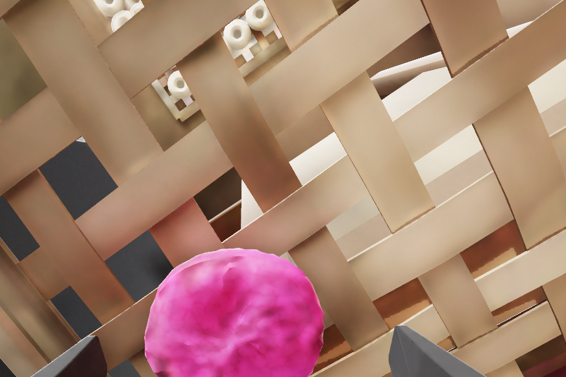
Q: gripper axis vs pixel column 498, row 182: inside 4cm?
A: no
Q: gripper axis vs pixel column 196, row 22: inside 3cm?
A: no
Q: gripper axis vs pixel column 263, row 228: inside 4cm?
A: yes
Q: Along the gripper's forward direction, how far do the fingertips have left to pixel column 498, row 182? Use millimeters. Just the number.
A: 44
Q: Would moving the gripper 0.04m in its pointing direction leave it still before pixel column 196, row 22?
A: yes
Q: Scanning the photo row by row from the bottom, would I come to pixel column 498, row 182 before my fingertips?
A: no
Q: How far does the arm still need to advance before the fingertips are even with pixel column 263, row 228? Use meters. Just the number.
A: 0.039
